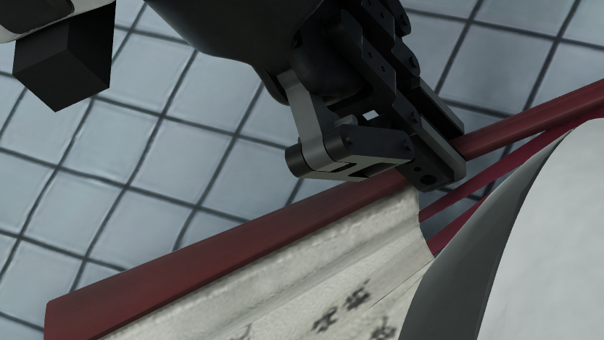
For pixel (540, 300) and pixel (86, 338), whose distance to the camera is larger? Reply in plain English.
I'd go with pixel (86, 338).
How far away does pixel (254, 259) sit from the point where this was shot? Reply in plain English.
Its depth is about 1020 millimeters.
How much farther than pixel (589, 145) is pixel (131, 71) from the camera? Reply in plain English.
Close to 739 millimeters.
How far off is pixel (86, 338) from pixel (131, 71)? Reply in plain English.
~153 millimeters
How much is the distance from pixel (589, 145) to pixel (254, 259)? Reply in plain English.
About 611 millimeters.
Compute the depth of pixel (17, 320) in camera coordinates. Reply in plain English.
1117 millimeters from the camera.
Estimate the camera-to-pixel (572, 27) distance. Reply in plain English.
I'd estimate 1020 millimeters.
